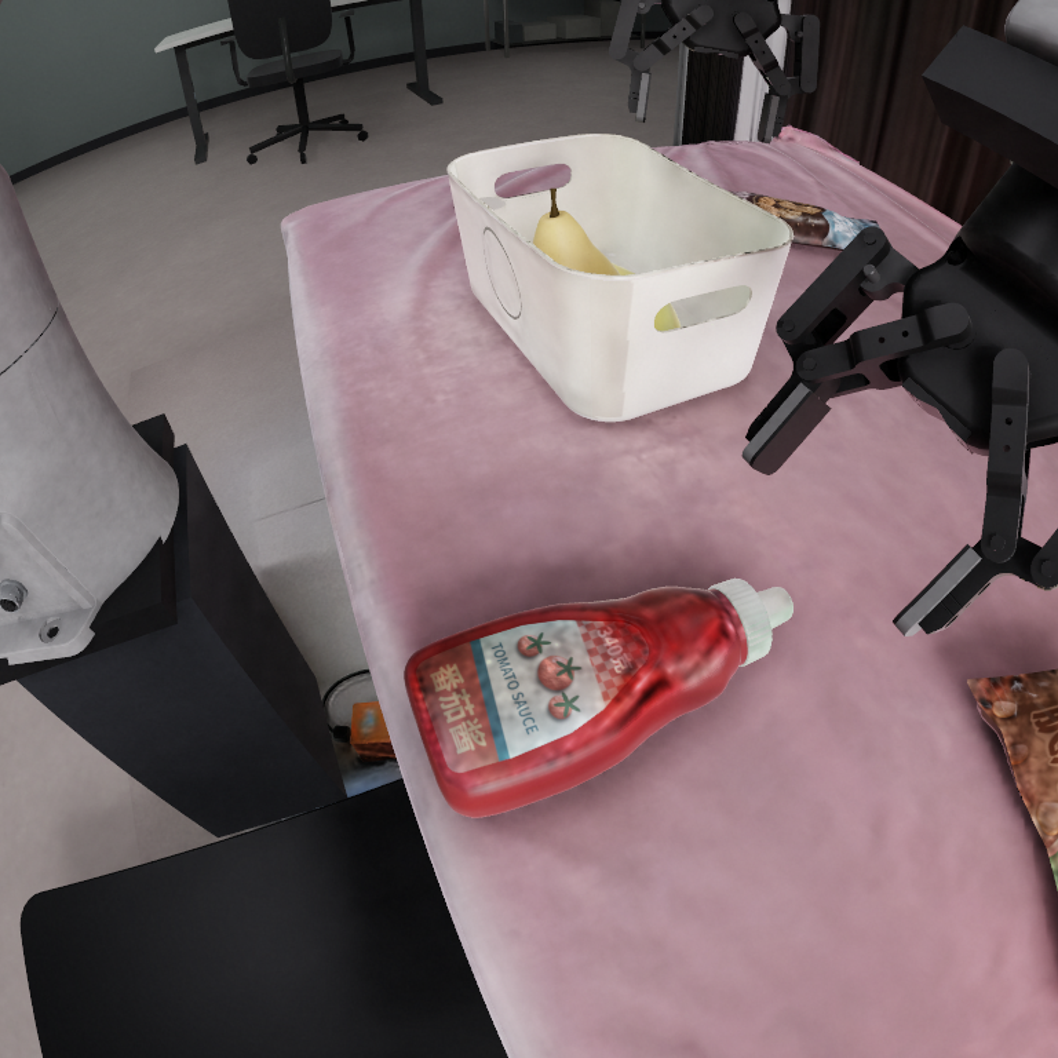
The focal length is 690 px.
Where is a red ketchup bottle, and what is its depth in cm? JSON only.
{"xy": [536, 725], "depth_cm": 25.5}
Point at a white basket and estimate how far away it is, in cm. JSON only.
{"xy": [712, 280], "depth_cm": 36.0}
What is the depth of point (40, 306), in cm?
24.4
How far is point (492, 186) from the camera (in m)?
0.496
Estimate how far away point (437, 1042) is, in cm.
61.0
